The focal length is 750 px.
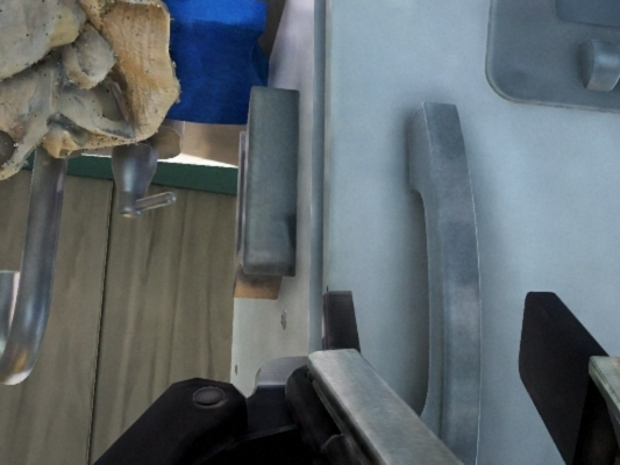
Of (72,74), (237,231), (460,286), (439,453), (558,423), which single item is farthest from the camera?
(72,74)

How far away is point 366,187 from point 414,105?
1.41 inches

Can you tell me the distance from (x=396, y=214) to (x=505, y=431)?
7.6 centimetres

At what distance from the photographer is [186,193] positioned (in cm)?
175.0

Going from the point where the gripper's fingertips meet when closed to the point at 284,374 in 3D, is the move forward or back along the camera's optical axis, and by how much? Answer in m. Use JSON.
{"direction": "back", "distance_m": 0.037}

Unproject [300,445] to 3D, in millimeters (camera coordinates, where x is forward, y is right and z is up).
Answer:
(119, -1, -34)

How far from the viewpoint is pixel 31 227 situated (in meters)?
0.442

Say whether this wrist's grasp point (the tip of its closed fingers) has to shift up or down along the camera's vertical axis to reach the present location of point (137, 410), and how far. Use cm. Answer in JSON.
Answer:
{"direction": "down", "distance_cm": 35.4}

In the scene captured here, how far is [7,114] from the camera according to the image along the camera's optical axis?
1.197 ft

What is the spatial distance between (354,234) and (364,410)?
5.45 inches

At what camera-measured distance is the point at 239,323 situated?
1.564 feet

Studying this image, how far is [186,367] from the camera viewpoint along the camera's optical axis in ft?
5.397

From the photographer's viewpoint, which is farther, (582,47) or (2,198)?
(2,198)

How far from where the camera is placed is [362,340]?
0.230 metres

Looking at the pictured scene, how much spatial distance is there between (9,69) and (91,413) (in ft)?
4.333

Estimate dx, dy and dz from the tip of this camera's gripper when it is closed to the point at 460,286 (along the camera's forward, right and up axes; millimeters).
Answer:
(38, 13, 6)

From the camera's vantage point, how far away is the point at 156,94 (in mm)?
384

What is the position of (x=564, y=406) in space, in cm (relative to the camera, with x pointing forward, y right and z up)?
(14.4, 4.9, -3.3)

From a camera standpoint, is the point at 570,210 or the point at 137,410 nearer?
the point at 570,210

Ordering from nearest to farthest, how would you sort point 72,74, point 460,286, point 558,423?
point 558,423 < point 460,286 < point 72,74

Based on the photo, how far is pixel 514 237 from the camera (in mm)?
250

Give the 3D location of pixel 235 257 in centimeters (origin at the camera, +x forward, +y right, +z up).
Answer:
(30.4, -3.0, -1.0)

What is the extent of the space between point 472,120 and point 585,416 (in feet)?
0.470

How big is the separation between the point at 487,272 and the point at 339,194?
0.180ft

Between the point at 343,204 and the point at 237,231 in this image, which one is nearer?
the point at 343,204

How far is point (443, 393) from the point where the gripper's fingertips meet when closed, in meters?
0.039

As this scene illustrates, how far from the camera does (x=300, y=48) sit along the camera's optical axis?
0.977 feet
